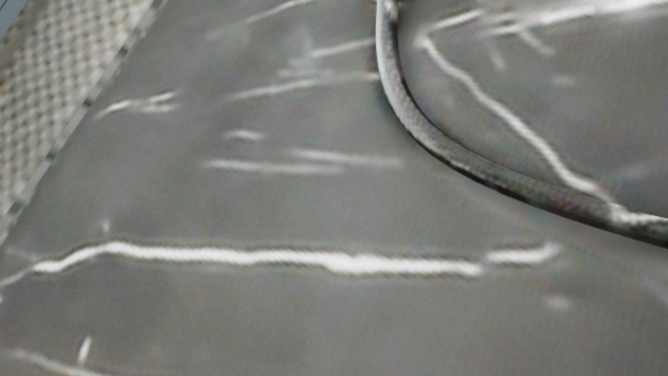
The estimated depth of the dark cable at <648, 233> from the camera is 0.121 m.
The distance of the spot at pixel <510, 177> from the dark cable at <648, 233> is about 0.030 m.
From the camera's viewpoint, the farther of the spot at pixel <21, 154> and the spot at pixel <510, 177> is the spot at pixel <21, 154>.
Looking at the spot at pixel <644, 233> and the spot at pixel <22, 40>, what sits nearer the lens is the spot at pixel <644, 233>.
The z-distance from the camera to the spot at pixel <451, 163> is 0.141 m.
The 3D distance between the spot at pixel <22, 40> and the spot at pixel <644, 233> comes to 0.222 m.
